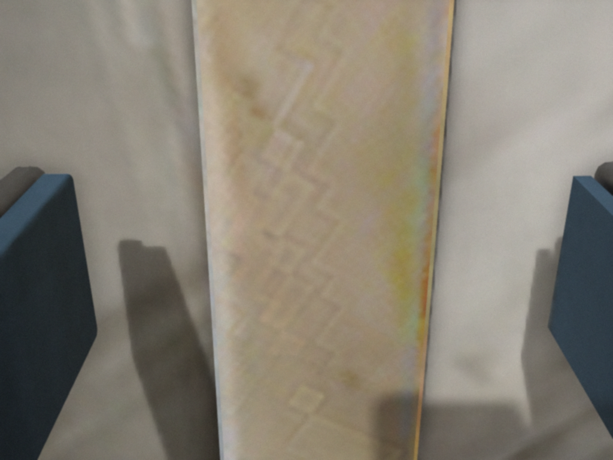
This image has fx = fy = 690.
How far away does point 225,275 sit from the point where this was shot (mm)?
It's roughly 93 mm from the lens.
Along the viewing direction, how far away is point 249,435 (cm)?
Depth: 10.5 cm.
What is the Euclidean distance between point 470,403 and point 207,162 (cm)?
Estimated: 6.4 cm.
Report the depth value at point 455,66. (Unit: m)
About 0.093 m.
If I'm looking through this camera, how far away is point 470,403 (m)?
About 0.117 m from the camera.
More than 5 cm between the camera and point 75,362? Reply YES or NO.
YES.
